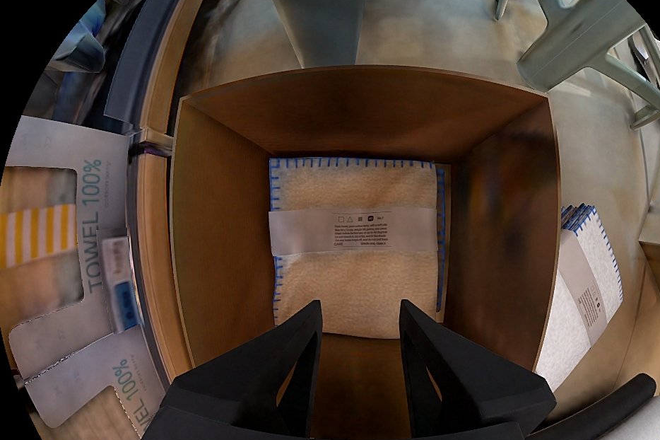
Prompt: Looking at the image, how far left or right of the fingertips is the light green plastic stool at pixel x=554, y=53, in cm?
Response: 24.4 cm to the right

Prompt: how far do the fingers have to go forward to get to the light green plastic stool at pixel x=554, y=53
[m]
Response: Around 0.187 m

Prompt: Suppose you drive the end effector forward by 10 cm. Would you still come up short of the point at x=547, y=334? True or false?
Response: False

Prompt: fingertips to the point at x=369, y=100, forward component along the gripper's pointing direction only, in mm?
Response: Around 67 mm

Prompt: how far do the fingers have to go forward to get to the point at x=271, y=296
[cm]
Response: Around 11.7 cm

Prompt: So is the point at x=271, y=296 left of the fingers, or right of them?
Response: Left

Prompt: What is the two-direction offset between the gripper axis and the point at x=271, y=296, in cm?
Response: 9.5 cm to the left, 8.0 cm down

